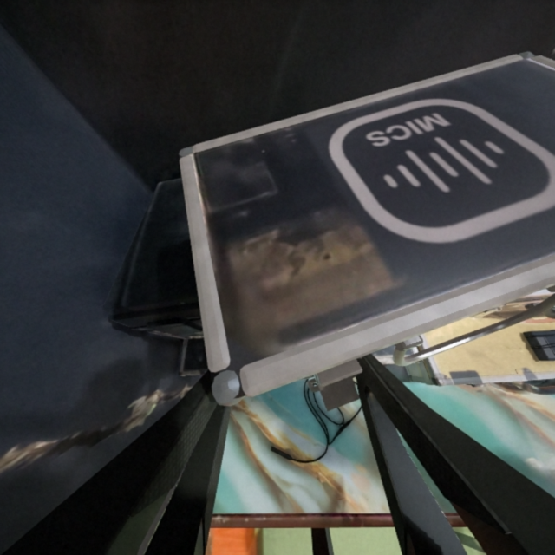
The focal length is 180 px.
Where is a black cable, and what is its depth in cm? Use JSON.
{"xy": [329, 443], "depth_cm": 36.3}
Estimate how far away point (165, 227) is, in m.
0.248
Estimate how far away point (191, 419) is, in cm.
5.4
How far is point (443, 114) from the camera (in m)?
0.109
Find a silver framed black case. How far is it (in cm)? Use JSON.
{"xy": [360, 255], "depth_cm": 7.4}
